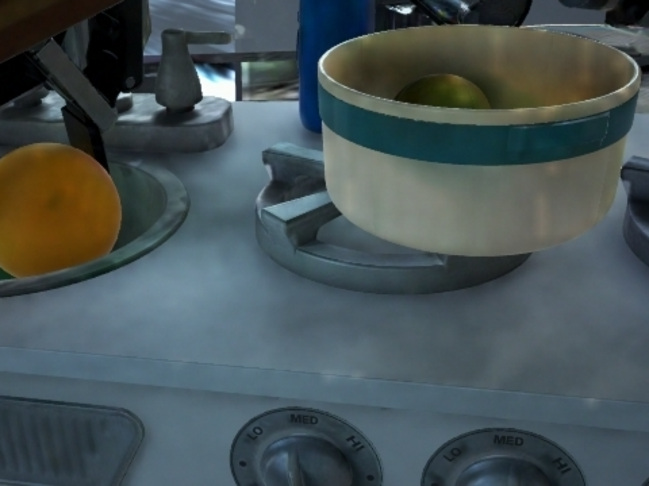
How far back from the lens is point (641,272) in centimeters? Digits only.
36.9

What's the straight distance from the cream bowl at pixel (571,155) over to point (632,398) in centimeters? Digits only.
8.4

I want to know how far the cream bowl at pixel (571,155) is from the camera. Answer in centimeters. Digits only.
30.3

Where along the depth axis is point (586,378), counting from the camera in centimeters? Digits only.
30.2

